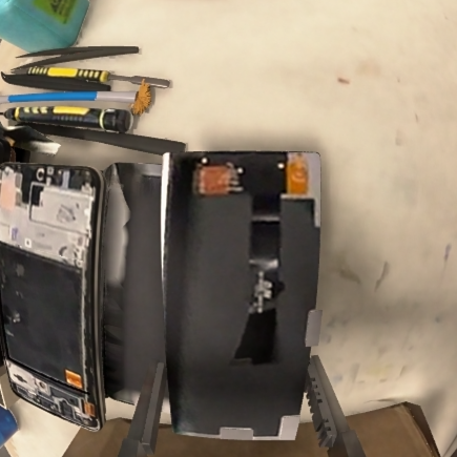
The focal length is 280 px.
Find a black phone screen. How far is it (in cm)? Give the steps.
Pixel: (267, 274)
Endpoints: (162, 295), (317, 294)
Apparent size = √((317 − 162)² + (295 − 294)²) = 155 px
Real size ≈ 6.5 cm
Distance = focal length × real size / apparent size = 280 × 6.5 / 155 = 11.7 cm
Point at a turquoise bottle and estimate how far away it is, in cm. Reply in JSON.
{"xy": [24, 9], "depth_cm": 10.4}
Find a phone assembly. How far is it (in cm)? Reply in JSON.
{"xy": [26, 277], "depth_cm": 12.6}
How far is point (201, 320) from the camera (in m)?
0.113
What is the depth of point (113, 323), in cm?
14.7
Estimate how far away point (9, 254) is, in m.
0.127
